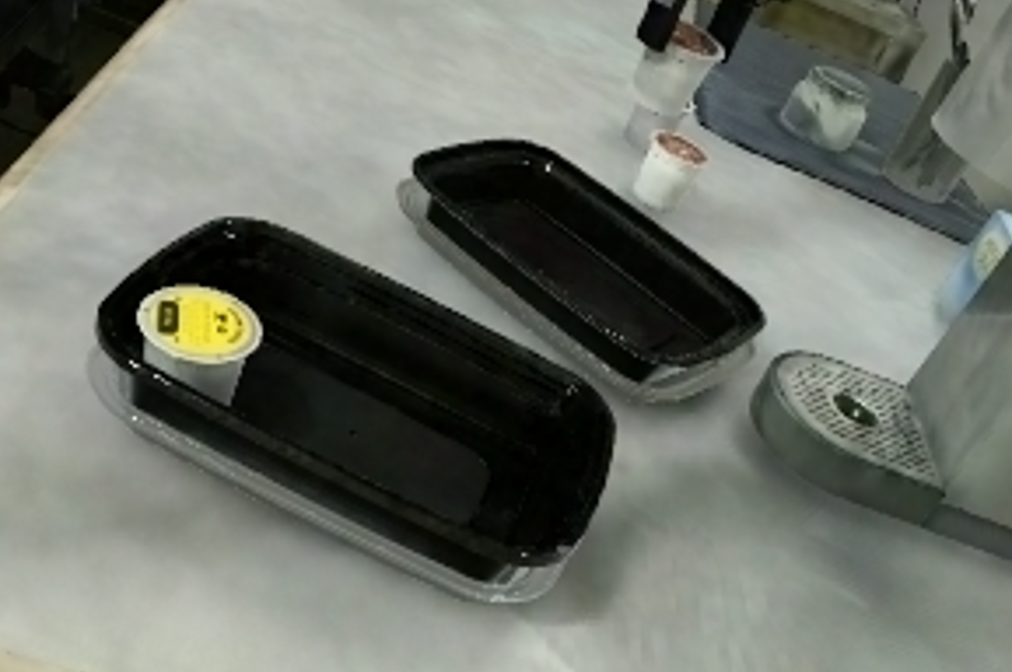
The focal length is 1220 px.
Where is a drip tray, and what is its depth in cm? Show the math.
Location: (831, 439)
Edges: (752, 395), (934, 465)
Size in the image = √((934 - 752)² + (465 - 395)²) = 195 px
Real size ≈ 10.9 cm
Depth = focal length × real size / size in the image = 1220 × 10.9 / 195 = 68.2 cm
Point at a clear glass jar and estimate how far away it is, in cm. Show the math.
Location: (817, 110)
Edges: (788, 99), (857, 135)
Size in the image = √((857 - 788)² + (135 - 99)²) = 78 px
Real size ≈ 7.4 cm
Depth = focal length × real size / size in the image = 1220 × 7.4 / 78 = 115.7 cm
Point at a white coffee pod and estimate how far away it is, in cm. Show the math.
Location: (660, 82)
Edges: (643, 104), (703, 28)
Size in the image = √((703 - 643)² + (104 - 28)²) = 97 px
Real size ≈ 5.9 cm
Depth = focal length × real size / size in the image = 1220 × 5.9 / 97 = 74.2 cm
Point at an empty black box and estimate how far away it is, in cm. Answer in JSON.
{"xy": [555, 267], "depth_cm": 75.7}
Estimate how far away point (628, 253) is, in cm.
78.5
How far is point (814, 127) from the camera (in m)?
1.150
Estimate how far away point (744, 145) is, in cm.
108.5
